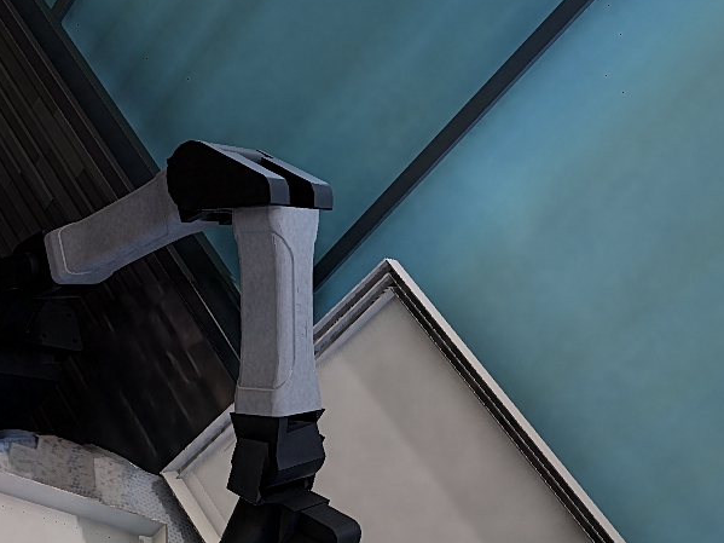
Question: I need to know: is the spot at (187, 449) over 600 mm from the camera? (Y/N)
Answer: Y.

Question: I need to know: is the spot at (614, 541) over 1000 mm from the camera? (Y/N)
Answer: N.

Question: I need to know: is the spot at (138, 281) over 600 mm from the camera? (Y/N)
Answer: Y.

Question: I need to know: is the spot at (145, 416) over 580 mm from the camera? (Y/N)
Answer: Y.

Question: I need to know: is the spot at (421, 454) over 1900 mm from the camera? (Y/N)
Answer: N.

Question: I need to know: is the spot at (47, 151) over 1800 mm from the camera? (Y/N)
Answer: N.

